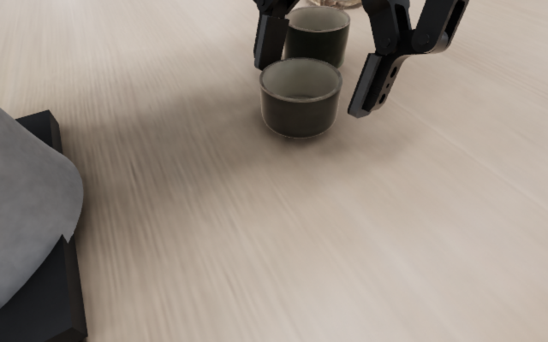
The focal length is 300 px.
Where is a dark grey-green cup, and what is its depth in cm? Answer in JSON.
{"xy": [298, 97], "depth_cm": 24.2}
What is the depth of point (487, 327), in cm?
12.9
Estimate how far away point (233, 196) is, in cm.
18.0
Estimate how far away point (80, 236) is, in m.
0.16
